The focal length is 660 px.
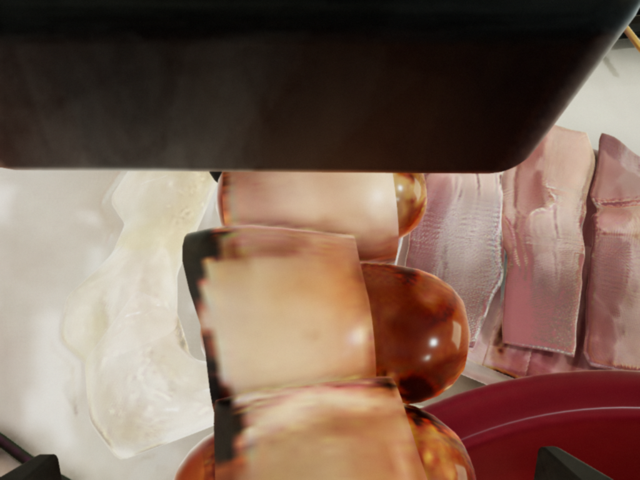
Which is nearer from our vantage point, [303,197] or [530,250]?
[303,197]

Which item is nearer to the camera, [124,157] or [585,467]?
[124,157]

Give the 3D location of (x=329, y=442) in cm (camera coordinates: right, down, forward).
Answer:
(0.1, 3.3, 10.7)

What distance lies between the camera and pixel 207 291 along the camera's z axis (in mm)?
124

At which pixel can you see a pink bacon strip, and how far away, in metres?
(540,196), 0.344 metres

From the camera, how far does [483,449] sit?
0.624 feet

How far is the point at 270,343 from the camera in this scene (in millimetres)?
119

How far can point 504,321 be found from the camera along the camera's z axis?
0.294 metres

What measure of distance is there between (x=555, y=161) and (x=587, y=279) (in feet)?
0.232

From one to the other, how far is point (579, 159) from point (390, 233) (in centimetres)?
25.8

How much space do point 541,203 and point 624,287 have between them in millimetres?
59

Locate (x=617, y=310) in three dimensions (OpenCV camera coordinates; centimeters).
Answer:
(13.5, 3.2, 30.0)

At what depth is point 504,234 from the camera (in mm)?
328

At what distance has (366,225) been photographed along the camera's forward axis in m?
0.137

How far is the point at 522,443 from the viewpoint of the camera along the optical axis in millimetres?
195

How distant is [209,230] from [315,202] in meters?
0.023

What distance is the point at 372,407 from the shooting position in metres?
0.111

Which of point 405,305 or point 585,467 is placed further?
point 405,305
